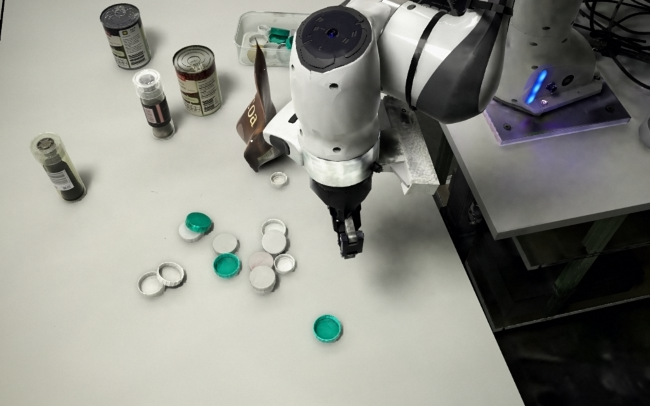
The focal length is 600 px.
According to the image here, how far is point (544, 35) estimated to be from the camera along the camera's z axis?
0.987 meters

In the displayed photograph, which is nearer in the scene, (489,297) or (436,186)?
(436,186)

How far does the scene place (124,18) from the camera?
115.3 centimetres

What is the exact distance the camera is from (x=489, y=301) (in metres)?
1.574

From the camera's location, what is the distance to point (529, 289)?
58.40 inches

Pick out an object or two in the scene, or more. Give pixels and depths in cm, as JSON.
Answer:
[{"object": "green disc", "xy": [329, 327], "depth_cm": 88.6}, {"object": "white ring", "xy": [166, 277], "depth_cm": 92.3}, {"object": "brown pouch", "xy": [254, 150], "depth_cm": 100.0}, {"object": "shaker", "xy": [49, 148], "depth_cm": 92.1}, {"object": "tin can", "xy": [197, 70], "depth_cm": 106.1}]

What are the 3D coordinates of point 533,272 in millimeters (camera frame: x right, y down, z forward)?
(524, 175, 1511)

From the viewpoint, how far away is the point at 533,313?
5.094ft

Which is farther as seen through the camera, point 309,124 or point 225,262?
point 225,262

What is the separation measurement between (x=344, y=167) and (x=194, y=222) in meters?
0.419

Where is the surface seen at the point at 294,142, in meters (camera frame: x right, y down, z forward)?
(-0.032, -0.065, 0.643)

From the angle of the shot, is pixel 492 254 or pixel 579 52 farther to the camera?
pixel 492 254

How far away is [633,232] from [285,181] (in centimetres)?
80.1

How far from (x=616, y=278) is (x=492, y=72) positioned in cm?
113.9

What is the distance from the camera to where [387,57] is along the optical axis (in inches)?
23.04

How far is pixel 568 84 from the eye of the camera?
43.13 inches

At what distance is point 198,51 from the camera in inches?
42.96

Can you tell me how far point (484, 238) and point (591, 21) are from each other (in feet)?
2.086
